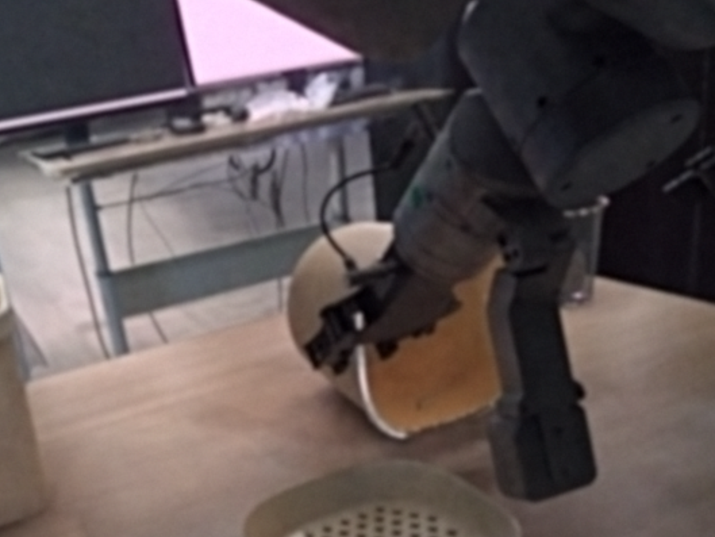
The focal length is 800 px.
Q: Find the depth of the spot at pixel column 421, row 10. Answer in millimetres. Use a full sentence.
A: The spot at pixel column 421, row 10 lies at roughly 293 millimeters from the camera.
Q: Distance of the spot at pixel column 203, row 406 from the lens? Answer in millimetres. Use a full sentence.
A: The spot at pixel column 203, row 406 sits 680 millimeters from the camera.
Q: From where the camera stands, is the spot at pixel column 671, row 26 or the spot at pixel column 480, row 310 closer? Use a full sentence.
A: Out of the spot at pixel column 671, row 26 and the spot at pixel column 480, row 310, closest to the camera is the spot at pixel column 671, row 26.
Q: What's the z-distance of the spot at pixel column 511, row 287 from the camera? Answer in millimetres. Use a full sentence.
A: The depth of the spot at pixel column 511, row 287 is 381 millimeters.
